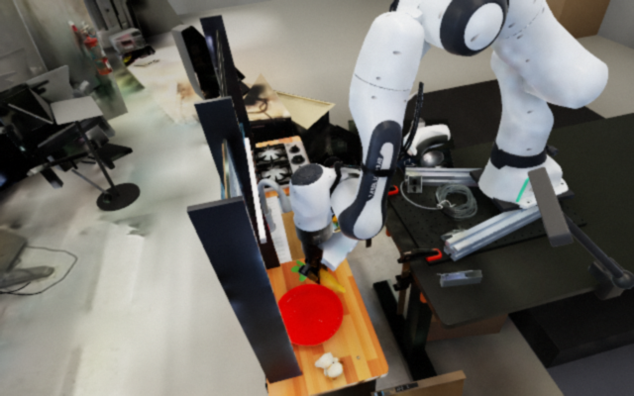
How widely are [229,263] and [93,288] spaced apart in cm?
161.8

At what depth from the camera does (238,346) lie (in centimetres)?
155.0

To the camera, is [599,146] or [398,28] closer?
[398,28]

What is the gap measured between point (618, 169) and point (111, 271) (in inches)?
85.68

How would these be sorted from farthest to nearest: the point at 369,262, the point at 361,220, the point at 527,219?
the point at 369,262, the point at 527,219, the point at 361,220

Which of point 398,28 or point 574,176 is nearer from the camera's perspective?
point 398,28

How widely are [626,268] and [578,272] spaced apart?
0.113 metres

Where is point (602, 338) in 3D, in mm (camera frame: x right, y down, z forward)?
(999, 490, 1301)

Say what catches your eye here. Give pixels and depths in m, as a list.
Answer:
- white garlic (336, 366): 0.846 m
- yellow carrot (332, 285): 0.963 m

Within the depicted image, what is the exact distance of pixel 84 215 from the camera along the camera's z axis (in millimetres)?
2264

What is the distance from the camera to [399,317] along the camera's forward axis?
1.550m

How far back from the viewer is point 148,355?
155.1 cm

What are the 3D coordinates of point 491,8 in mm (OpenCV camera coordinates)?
(258, -280, 549)

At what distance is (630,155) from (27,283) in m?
2.644

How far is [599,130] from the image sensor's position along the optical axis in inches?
51.66

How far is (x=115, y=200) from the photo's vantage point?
231.9 cm

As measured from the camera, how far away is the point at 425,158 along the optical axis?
1148mm

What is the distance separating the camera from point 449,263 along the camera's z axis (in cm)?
92.0
